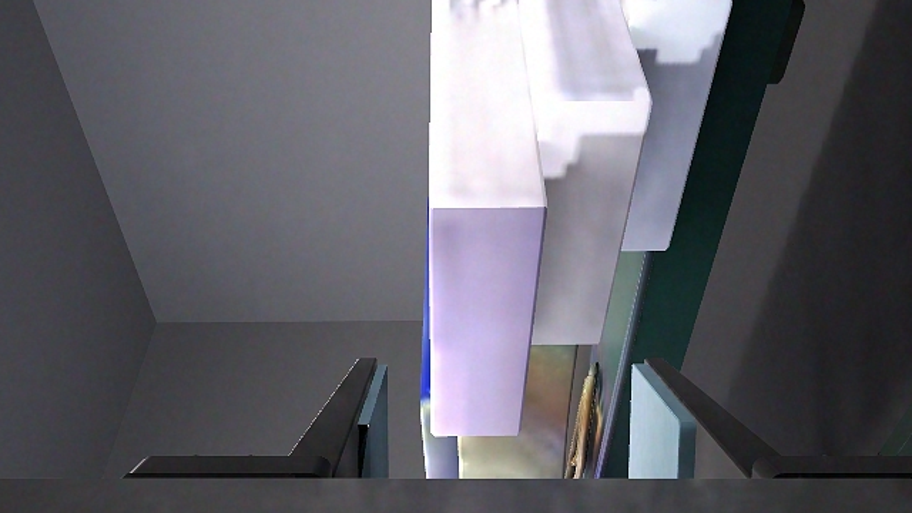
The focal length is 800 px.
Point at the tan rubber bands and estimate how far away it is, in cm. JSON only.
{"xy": [589, 385], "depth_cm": 45.0}
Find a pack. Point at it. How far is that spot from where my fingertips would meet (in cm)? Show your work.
Where the fingertips would meet: at (510, 424), depth ~ 18.0 cm
Pack: at (486, 181), depth ~ 20.9 cm
Ahead = object depth - fingertip depth = 20.9 - 18.0 = 2.9 cm
Right of the fingertips ~ -0.4 cm
Down from the fingertips ~ -5.7 cm
Total distance = sqrt(ahead**2 + right**2 + down**2) = sqrt(2.9**2 + (-0.4)**2 + (-5.7)**2) = 6.4 cm
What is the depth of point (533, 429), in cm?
52.1
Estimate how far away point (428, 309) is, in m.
0.59
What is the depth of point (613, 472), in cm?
47.2
